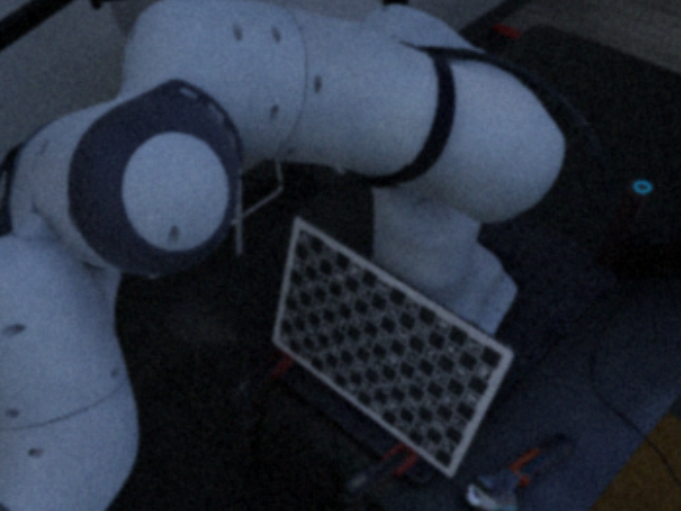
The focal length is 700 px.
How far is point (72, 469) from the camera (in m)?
0.46
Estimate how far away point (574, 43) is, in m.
1.32
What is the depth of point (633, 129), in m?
1.17
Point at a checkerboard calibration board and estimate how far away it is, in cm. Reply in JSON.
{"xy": [448, 395], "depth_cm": 77.2}
